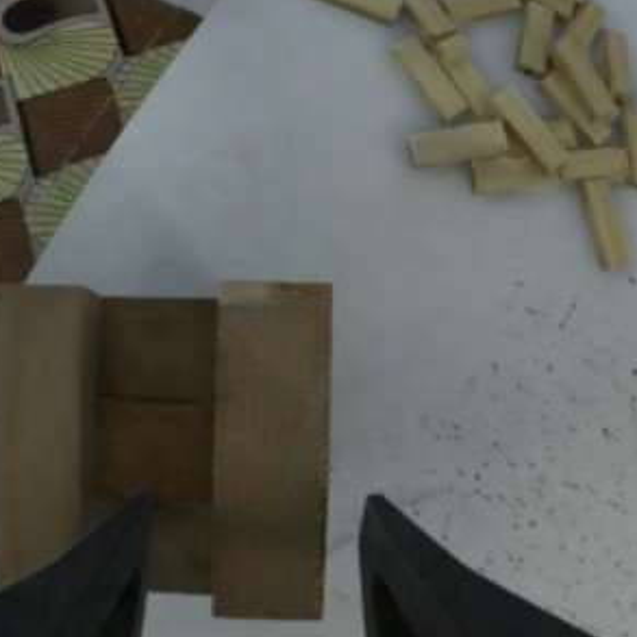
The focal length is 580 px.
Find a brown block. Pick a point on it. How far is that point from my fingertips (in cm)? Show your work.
Where the fingertips would meet: pixel (255, 520), depth ≈ 10.3 cm
Brown block: pixel (257, 440), depth ≈ 10.7 cm
Ahead = object depth - fingertip depth = 10.7 - 10.3 = 0.4 cm
Right of the fingertips ≈ 0.0 cm
Down from the fingertips ≈ -1.6 cm
Distance = sqrt(ahead^2 + right^2 + down^2) = sqrt(0.4^2 + 0.0^2 + (-1.6)^2) = 1.6 cm
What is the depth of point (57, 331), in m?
0.112
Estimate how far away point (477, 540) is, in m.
0.253
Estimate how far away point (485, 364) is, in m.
0.273
